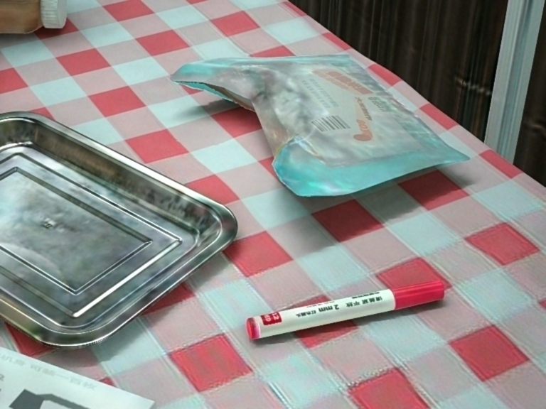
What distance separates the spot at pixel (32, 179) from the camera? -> around 0.814 m
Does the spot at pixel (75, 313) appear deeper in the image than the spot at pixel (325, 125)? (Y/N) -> N
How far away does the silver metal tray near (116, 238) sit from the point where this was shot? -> around 0.757 m
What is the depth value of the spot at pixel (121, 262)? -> around 0.735 m
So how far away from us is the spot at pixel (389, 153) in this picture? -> around 0.798 m
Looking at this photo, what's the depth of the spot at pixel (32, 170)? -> around 0.822 m
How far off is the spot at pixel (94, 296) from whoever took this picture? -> around 0.705 m
